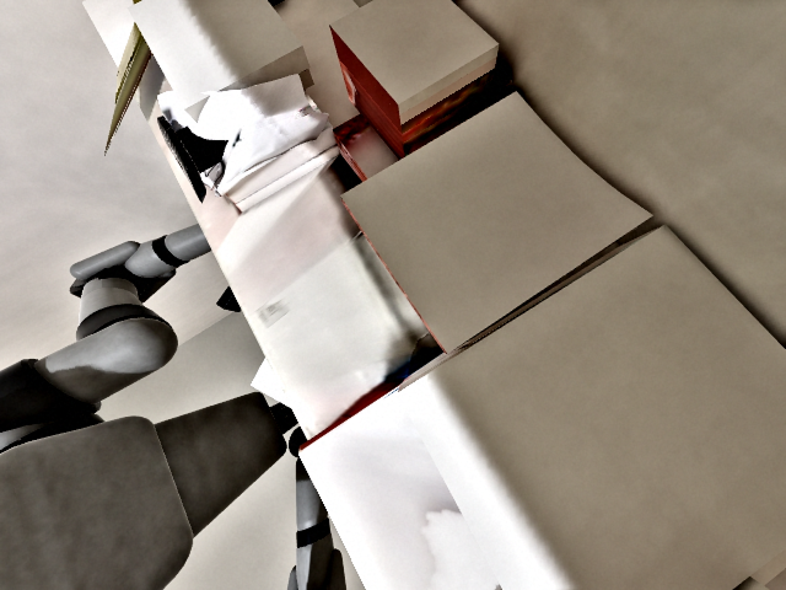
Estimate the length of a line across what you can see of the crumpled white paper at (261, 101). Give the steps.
Actual span ≈ 14.3 cm
Endpoints: (203, 137), (300, 78)
Apparent span = √((300 − 203)² + (137 − 78)²) = 114 px
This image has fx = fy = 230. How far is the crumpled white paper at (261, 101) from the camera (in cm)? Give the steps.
Distance from the camera = focal length × actual span ÷ apparent span = 230 × 14.3 ÷ 114 = 28.9 cm
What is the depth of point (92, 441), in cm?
24.8
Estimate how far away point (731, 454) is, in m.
0.17
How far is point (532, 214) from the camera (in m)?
0.22
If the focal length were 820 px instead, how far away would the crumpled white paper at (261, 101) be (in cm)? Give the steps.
Distance from the camera = focal length × actual span ÷ apparent span = 820 × 14.3 ÷ 114 = 102.9 cm
